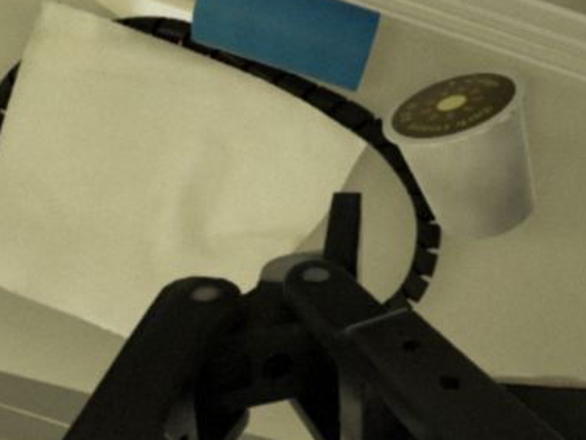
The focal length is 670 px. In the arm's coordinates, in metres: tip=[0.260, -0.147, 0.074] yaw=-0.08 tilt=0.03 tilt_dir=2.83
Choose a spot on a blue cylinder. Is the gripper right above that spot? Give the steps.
Blue cylinder: at (334, 31)
Where the gripper would land: (476, 159)
Offset right in the picture: about -0.046 m
Offset up in the picture: about 0.037 m
Picture right, in the arm's axes = (cos(yaw), sin(yaw)) = (cos(-0.08), sin(-0.08)) = (0.997, -0.080)
Picture up, in the arm's axes = (-sin(yaw), cos(yaw)) = (0.080, 0.997)
Move = offset right * picture right + offset up * picture up = -0.046 * (0.997, -0.080) + 0.037 * (0.080, 0.997) = (-0.043, 0.041) m
Target = tip + move = (0.260, -0.147) + (-0.043, 0.041) = (0.217, -0.106) m
Distance to move = sqrt((-0.043)^2 + 0.041^2) = 0.059 m
Lined up (within 0.02 m)? 0.059 >= 0.02, so no
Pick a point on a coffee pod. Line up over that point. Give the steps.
Coffee pod: at (467, 123)
Where the gripper would land: (476, 159)
Offset right in the picture: about -0.004 m
Offset up in the picture: about 0.012 m
Picture right, in the arm's axes = (cos(yaw), sin(yaw)) = (cos(-0.08), sin(-0.08)) = (0.997, -0.080)
Picture up, in the arm's axes = (-sin(yaw), cos(yaw)) = (0.080, 0.997)
Move = offset right * picture right + offset up * picture up = -0.004 * (0.997, -0.080) + 0.012 * (0.080, 0.997) = (-0.003, 0.012) m
Target = tip + move = (0.260, -0.147) + (-0.003, 0.012) = (0.257, -0.135) m
Distance to move = sqrt((-0.003)^2 + 0.012^2) = 0.012 m
Lined up already (within 0.02 m)? 0.012 < 0.02, so yes
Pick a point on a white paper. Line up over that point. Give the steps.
White paper: at (120, 176)
Where the gripper would land: (476, 159)
Offset right in the picture: about -0.132 m
Offset up in the picture: about -0.021 m
Picture right, in the arm's axes = (cos(yaw), sin(yaw)) = (cos(-0.08), sin(-0.08)) = (0.997, -0.080)
Picture up, in the arm's axes = (-sin(yaw), cos(yaw)) = (0.080, 0.997)
Move = offset right * picture right + offset up * picture up = -0.132 * (0.997, -0.080) + (-0.021) * (0.080, 0.997) = (-0.133, -0.010) m
Target = tip + move = (0.260, -0.147) + (-0.133, -0.010) = (0.127, -0.157) m
Distance to move = sqrt((-0.133)^2 + (-0.010)^2) = 0.133 m
Lined up already (within 0.02 m)? 0.133 >= 0.02, so no
